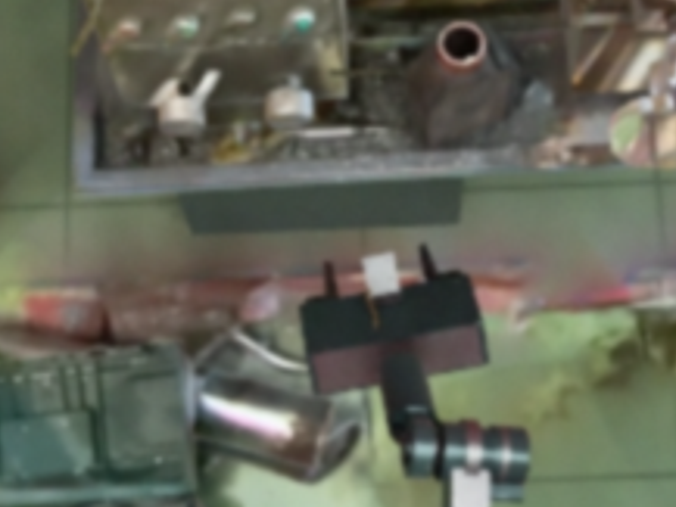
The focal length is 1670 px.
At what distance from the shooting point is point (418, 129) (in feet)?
5.501

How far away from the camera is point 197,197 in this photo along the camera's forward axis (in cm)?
211.1

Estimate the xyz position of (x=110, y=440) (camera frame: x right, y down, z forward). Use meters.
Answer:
(-0.281, 0.231, 2.058)

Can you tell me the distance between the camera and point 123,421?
81.30 inches

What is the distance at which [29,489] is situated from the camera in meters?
2.049

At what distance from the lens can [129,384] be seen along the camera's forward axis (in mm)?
2080

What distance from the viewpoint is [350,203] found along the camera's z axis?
214.9cm

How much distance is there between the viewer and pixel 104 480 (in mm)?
2042

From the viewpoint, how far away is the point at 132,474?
2.043m

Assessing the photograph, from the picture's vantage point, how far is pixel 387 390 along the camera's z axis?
52.25 inches
